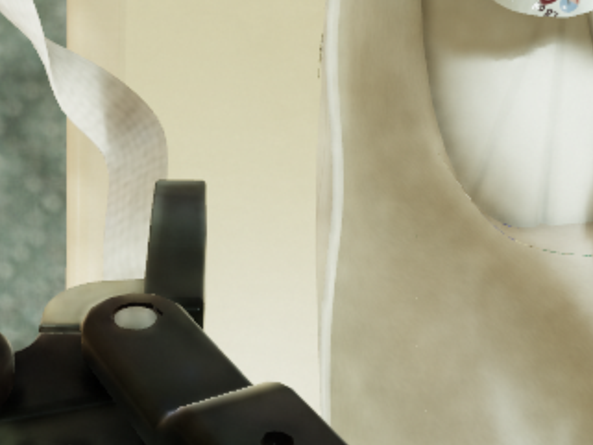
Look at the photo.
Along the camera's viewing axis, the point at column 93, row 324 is 117 millimetres out.
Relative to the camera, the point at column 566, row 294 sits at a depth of 489 millimetres.
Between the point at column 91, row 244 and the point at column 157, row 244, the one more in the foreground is the point at column 157, row 244.
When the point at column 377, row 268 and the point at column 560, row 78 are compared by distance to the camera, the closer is the point at column 377, row 268.
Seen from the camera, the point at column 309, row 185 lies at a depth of 566 millimetres.
